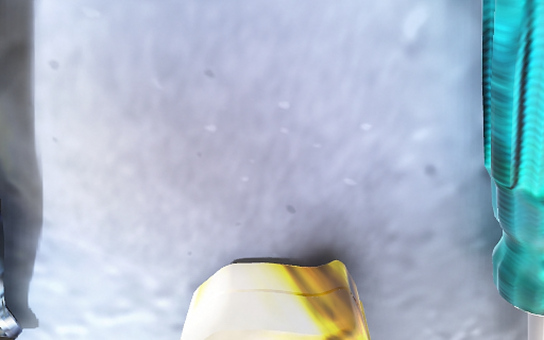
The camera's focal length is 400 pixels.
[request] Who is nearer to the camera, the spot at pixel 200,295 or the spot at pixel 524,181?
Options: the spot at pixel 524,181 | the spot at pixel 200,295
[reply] the spot at pixel 524,181
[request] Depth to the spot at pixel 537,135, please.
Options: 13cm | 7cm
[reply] 7cm
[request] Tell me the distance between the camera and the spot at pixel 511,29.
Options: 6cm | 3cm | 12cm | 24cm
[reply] 6cm
